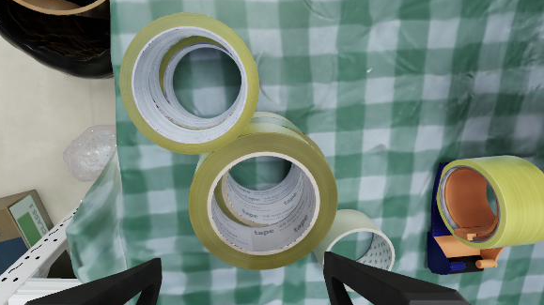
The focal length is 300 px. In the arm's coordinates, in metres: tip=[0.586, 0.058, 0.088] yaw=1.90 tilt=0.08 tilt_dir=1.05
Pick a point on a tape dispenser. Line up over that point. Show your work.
Tape dispenser: pixel (457, 197)
Going straight down, the gripper lands at: (234, 162)
Offset right in the image ≈ 0.264 m
Offset up in the image ≈ -0.044 m
Image right, in the arm's axes = (cos(yaw), sin(yaw)) = (cos(1.90), sin(1.90)) = (-0.323, 0.946)
Image up, in the arm's axes = (-sin(yaw), cos(yaw)) = (-0.946, -0.323)
Move = offset right × image right + offset up × image up = 0.264 × (-0.323, 0.946) + (-0.044) × (-0.946, -0.323) = (-0.044, 0.264) m
Goal = tip + move = (0.586, 0.058) + (-0.044, 0.264) = (0.542, 0.322) m
Distance to move = √((-0.044)² + 0.264²) = 0.268 m
Already lined up (within 0.02 m)? 0.268 ≥ 0.02, so no
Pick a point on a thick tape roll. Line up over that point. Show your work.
Thick tape roll: pixel (303, 231)
Going straight down, the gripper lands at: (234, 162)
Offset right in the image ≈ 0.052 m
Offset up in the image ≈ -0.020 m
Image right, in the arm's axes = (cos(yaw), sin(yaw)) = (cos(1.90), sin(1.90)) = (-0.323, 0.946)
Image up, in the arm's axes = (-sin(yaw), cos(yaw)) = (-0.946, -0.323)
Move = offset right × image right + offset up × image up = 0.052 × (-0.323, 0.946) + (-0.020) × (-0.946, -0.323) = (0.002, 0.056) m
Goal = tip + move = (0.586, 0.058) + (0.002, 0.056) = (0.588, 0.114) m
Distance to move = √(0.002² + 0.056²) = 0.056 m
Already lined up (within 0.02 m)? 0.056 ≥ 0.02, so no
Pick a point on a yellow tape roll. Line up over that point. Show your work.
Yellow tape roll: pixel (516, 223)
Going straight down, the gripper lands at: (234, 162)
Offset right in the image ≈ 0.256 m
Offset up in the image ≈ -0.034 m
Image right, in the arm's axes = (cos(yaw), sin(yaw)) = (cos(1.90), sin(1.90)) = (-0.323, 0.946)
Image up, in the arm's axes = (-sin(yaw), cos(yaw)) = (-0.946, -0.323)
Move = offset right × image right + offset up × image up = 0.256 × (-0.323, 0.946) + (-0.034) × (-0.946, -0.323) = (-0.051, 0.253) m
Goal = tip + move = (0.586, 0.058) + (-0.051, 0.253) = (0.535, 0.311) m
Distance to move = √((-0.051)² + 0.253²) = 0.258 m
Already lined up (within 0.02 m)? 0.258 ≥ 0.02, so no
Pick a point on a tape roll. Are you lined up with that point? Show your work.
Tape roll: pixel (155, 37)
Going straight down, the gripper lands at: (234, 162)
Offset right in the image ≈ -0.052 m
Offset up in the image ≈ 0.123 m
Image right, in the arm's axes = (cos(yaw), sin(yaw)) = (cos(1.90), sin(1.90)) = (-0.323, 0.946)
Image up, in the arm's axes = (-sin(yaw), cos(yaw)) = (-0.946, -0.323)
Move = offset right × image right + offset up × image up = -0.052 × (-0.323, 0.946) + 0.123 × (-0.946, -0.323) = (-0.100, -0.089) m
Goal = tip + move = (0.586, 0.058) + (-0.100, -0.089) = (0.486, -0.031) m
Distance to move = √((-0.100)² + (-0.089)²) = 0.134 m
Lined up (within 0.02 m)? 0.134 ≥ 0.02, so no
